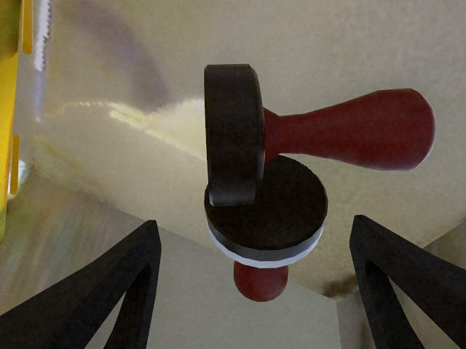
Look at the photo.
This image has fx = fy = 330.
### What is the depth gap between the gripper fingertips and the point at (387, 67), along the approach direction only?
0.023 meters

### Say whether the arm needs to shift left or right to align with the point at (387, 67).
right

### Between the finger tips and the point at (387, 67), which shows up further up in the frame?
the point at (387, 67)

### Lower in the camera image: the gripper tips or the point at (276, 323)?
the point at (276, 323)

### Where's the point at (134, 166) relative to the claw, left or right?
left

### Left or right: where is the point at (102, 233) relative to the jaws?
left

